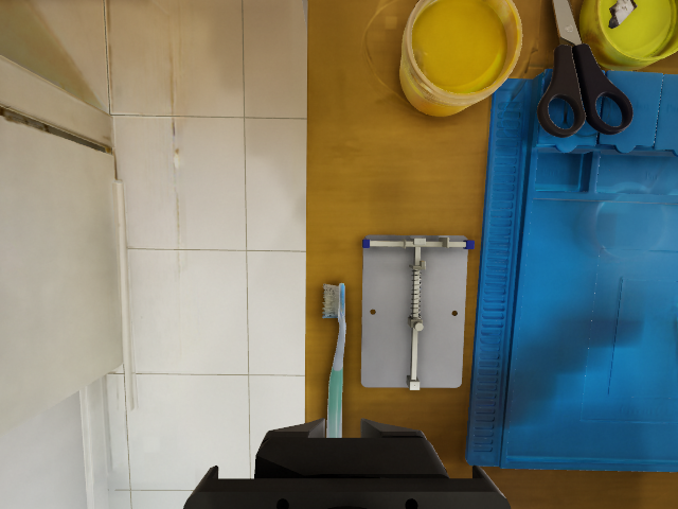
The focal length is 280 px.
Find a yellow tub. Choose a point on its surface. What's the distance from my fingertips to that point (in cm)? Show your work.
Where the fingertips would meet: at (342, 428), depth ≈ 18.5 cm
Yellow tub: at (452, 46), depth ≈ 17.6 cm
Forward = object depth - fingertip depth = 17.6 - 18.5 = -0.9 cm
Right of the fingertips ≈ 7.0 cm
Down from the fingertips ≈ -24.8 cm
Distance = sqrt(forward^2 + right^2 + down^2) = sqrt((-0.9)^2 + 7.0^2 + (-24.8)^2) = 25.8 cm
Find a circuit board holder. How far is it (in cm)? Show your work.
Location: (429, 294)
Edge pixels: (416, 390), (418, 235)
Span in pixels = sqrt((418 - 416)^2 + (390 - 235)^2) = 155 px
True span ≈ 11.8 cm
Depth = focal length * true span / span in pixels = 280 * 11.8 / 155 = 21.3 cm
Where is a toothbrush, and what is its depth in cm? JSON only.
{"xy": [335, 411], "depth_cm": 21.2}
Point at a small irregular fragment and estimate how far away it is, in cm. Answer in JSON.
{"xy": [619, 15], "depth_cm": 19.9}
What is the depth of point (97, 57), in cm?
88.9
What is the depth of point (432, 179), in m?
0.21
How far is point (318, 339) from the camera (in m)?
0.22
